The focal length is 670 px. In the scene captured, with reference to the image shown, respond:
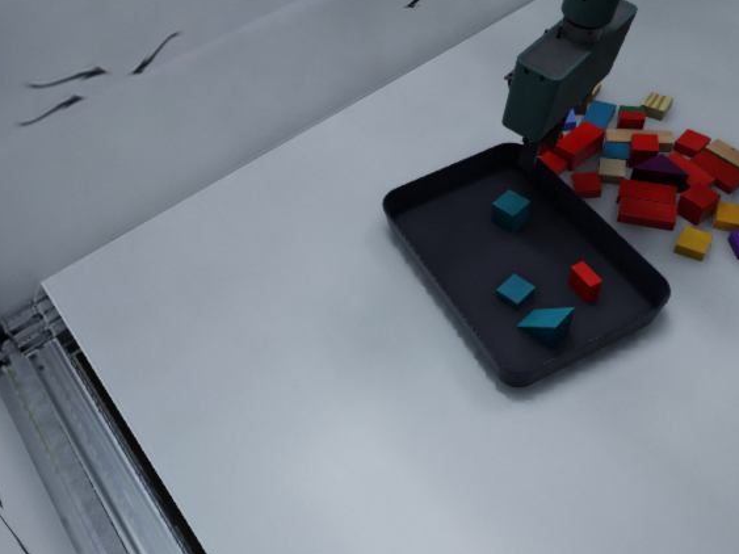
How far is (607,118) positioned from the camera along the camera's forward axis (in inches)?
32.88

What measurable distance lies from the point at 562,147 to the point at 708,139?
0.172 metres

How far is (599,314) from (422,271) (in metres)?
0.185

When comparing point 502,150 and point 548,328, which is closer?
point 548,328

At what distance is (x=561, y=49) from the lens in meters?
0.603

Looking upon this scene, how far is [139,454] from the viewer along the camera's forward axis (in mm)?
695

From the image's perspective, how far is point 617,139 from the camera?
80.8 centimetres

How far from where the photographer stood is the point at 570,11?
58.8 centimetres

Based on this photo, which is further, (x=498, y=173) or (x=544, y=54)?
(x=498, y=173)

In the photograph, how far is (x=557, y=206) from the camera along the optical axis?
76.1 cm

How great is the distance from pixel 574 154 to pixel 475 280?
0.670ft

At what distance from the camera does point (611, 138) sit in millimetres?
810

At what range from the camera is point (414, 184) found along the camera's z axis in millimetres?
769

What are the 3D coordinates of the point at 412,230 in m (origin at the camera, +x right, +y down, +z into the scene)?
(0.050, -0.053, 0.769)

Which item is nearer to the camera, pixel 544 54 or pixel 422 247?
pixel 544 54

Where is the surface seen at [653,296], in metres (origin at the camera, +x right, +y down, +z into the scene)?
(0.281, 0.019, 0.663)

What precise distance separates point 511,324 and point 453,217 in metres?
0.162

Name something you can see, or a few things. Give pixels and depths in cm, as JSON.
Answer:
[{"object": "red square block", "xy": [582, 181], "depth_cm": 77.1}, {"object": "striped wood block", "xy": [656, 101], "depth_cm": 84.2}, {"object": "teal cube", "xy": [516, 214], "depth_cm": 72.9}, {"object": "purple triangle block", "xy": [664, 167], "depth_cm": 75.0}, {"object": "dark grey storage box", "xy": [470, 243], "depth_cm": 74.6}, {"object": "red rectangular block", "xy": [662, 193], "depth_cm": 74.6}]
